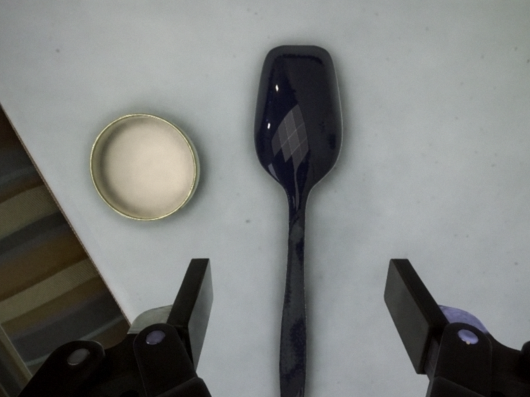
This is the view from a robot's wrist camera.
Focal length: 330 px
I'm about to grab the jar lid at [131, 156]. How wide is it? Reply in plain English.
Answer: In reality, the jar lid at [131, 156] is 2.7 in wide.
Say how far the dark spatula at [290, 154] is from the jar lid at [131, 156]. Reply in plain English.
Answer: The estimated distance from the jar lid at [131, 156] to the dark spatula at [290, 154] is 4.1 in.
